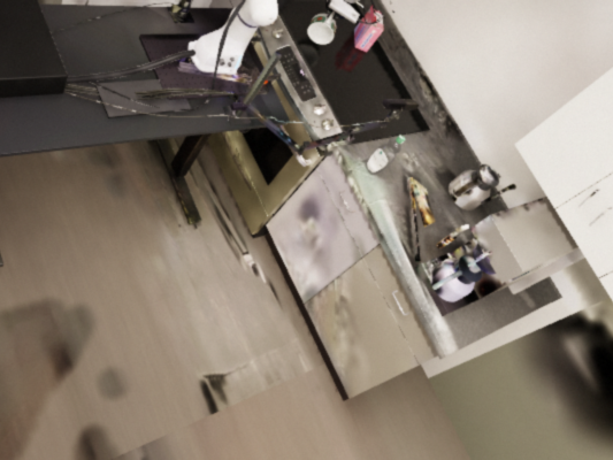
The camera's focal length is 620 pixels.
Looking at this photo, is point x=174, y=197 farther from the camera than the steel coffee carafe at pixel x=474, y=182?
Yep.
Depth reading at the packet at pixel x=424, y=215? In m, please. Number only.
2.6
Give the depth of the long thin strip at pixel x=416, y=247 relative to the camera. In m, please. Number only.
2.5
How far does the camera sit from point x=274, y=442? In m, please. Number only.
2.8
By how much does the camera's distance to point x=399, y=380 exceed its distance to point x=531, y=17? In m, please. Number only.
0.8
